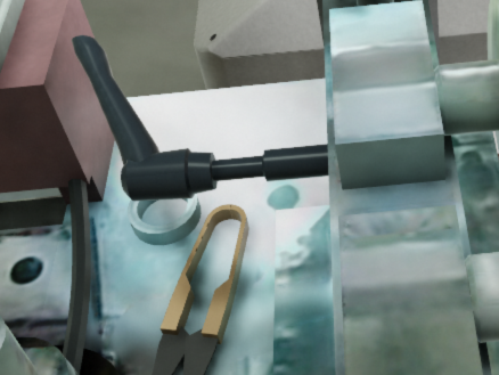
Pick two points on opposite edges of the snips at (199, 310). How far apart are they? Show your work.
Real size: about 2.7 cm
Edges: (169, 300), (228, 320)
Size in pixels = sqrt((228 - 169)^2 + (320 - 300)^2) = 62 px
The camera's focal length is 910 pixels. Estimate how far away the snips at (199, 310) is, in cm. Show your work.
Depth = focal length * real size / size in pixels = 910 * 2.7 / 62 = 39.6 cm
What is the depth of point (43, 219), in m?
0.463
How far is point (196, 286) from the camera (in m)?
0.401
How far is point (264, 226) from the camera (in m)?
0.422
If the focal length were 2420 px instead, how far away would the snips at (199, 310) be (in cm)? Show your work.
Depth = focal length * real size / size in pixels = 2420 * 2.7 / 62 = 105.4 cm
